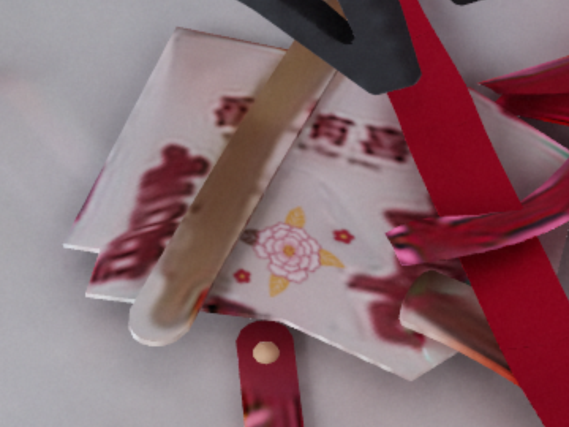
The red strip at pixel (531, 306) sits 59.2 centimeters from the camera.
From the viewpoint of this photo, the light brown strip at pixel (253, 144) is 63.3 centimeters away.
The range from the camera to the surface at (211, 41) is 66.7 centimeters.
